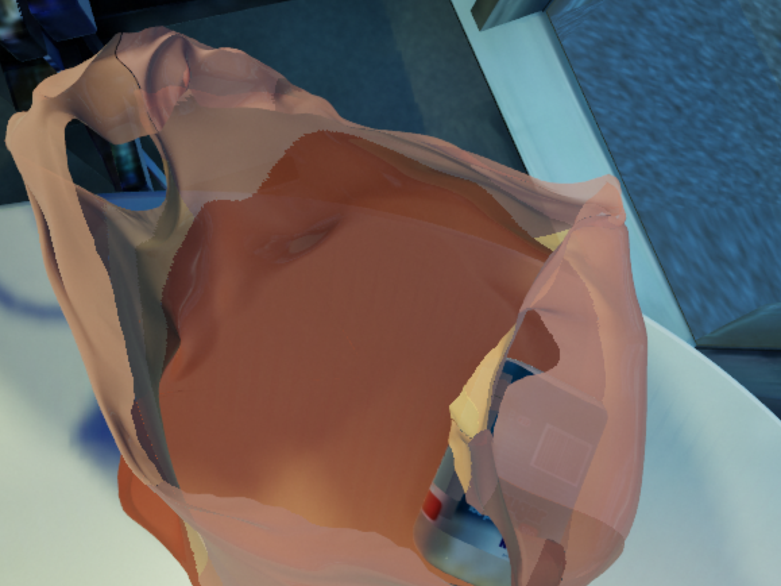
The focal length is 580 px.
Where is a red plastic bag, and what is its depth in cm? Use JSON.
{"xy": [281, 276], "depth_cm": 28.4}
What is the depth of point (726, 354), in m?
1.334
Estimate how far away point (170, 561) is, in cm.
26.2
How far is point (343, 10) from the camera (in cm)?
142.0
